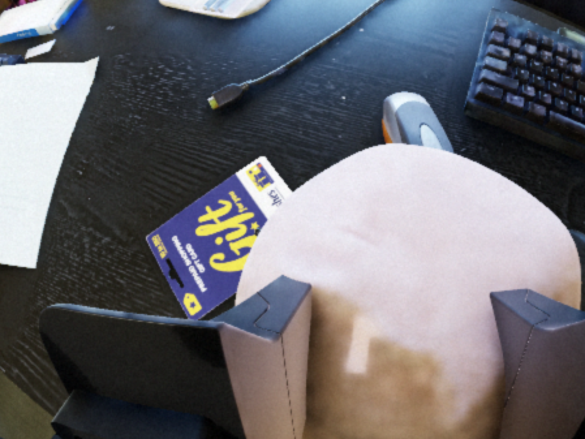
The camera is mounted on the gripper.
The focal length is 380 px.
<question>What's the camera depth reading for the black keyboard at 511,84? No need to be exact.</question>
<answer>30 cm</answer>
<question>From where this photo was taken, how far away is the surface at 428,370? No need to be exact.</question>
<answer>7 cm</answer>
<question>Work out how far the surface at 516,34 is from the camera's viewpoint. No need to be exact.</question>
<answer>33 cm</answer>
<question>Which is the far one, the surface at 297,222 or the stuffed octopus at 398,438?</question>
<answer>the surface at 297,222</answer>
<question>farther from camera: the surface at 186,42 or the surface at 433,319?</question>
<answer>the surface at 186,42</answer>
